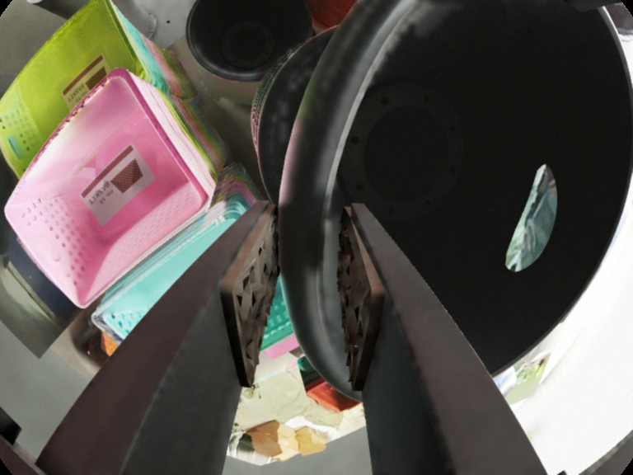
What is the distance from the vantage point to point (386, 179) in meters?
0.266

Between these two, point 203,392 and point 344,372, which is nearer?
point 203,392

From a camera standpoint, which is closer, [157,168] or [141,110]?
[141,110]

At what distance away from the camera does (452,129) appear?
0.258 m

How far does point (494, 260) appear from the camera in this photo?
0.241 meters

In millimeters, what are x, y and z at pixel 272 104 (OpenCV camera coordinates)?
(-42, -127, 231)

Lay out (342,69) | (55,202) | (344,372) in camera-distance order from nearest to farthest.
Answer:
(342,69) < (344,372) < (55,202)

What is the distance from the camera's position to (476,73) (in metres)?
0.179

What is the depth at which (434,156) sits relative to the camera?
262 mm

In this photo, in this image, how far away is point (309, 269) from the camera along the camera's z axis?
77 mm

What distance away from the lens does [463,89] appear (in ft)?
0.699

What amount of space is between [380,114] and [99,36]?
1.423 feet

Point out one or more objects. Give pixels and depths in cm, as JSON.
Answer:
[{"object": "pink basket", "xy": [115, 191], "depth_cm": 30.1}]

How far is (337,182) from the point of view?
259 mm

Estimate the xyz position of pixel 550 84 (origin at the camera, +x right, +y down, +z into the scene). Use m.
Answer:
(0.191, -0.125, 0.131)

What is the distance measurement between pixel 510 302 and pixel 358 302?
254mm

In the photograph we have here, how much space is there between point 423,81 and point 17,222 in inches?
19.84

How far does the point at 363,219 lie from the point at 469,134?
0.284m
